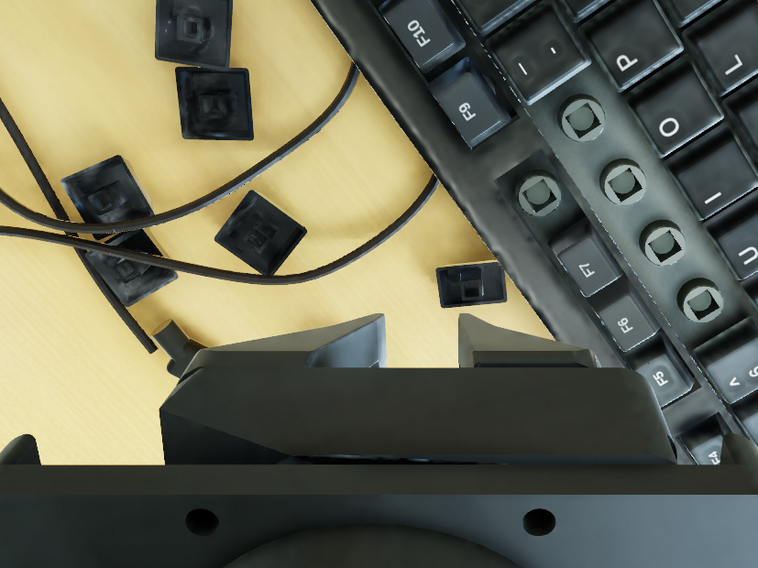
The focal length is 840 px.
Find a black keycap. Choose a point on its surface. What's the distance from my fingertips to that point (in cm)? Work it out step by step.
Where the fingertips would meet: at (422, 339), depth ≈ 20.4 cm
Black keycap: at (456, 278), depth ≈ 22.7 cm
Forward = object depth - fingertip depth = 22.7 - 20.4 = 2.3 cm
Right of the fingertips ≈ 0.8 cm
Down from the fingertips ≈ -1.4 cm
Distance = sqrt(forward^2 + right^2 + down^2) = sqrt(2.3^2 + 0.8^2 + (-1.4)^2) = 2.8 cm
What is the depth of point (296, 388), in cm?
12.0
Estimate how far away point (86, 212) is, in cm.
21.9
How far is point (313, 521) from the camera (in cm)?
9.9
